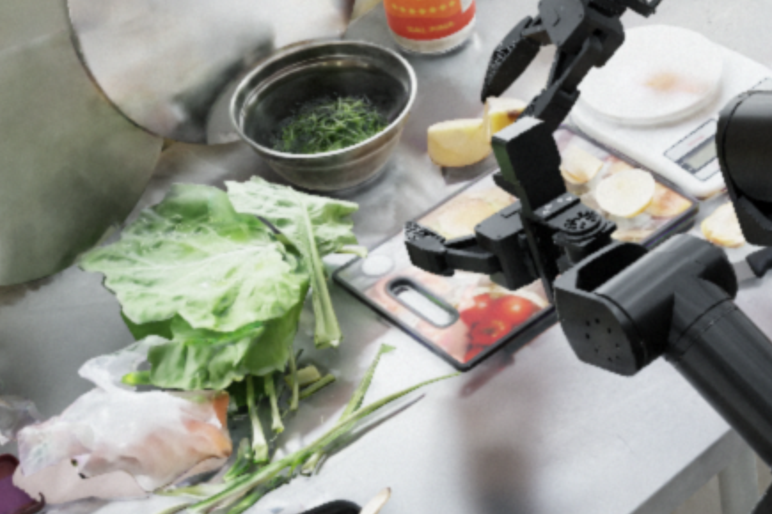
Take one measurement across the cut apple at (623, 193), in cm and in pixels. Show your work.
Actual size: about 5.8 cm
Edge pixels: (596, 193), (654, 193)
Apparent size = 654 - 596 = 58 px
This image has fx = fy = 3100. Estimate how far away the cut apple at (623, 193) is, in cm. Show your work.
Depth = focal length * actual size / apparent size = 3100 * 5.8 / 58 = 310.0 cm
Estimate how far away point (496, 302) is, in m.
2.958
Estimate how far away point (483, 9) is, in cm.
331.4
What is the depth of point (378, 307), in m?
2.968
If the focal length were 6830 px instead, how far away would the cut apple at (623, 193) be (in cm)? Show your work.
Depth = focal length * actual size / apparent size = 6830 * 5.8 / 58 = 683.0 cm
